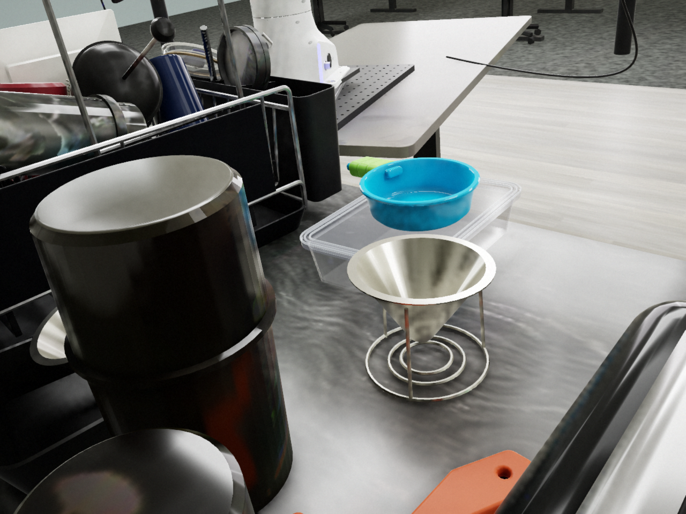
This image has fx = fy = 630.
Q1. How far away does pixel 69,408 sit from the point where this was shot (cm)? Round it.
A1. approximately 49 cm

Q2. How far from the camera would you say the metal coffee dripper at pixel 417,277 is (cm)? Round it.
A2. approximately 50 cm

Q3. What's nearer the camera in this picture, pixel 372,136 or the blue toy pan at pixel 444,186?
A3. the blue toy pan at pixel 444,186

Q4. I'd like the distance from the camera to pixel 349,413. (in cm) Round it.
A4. approximately 46 cm

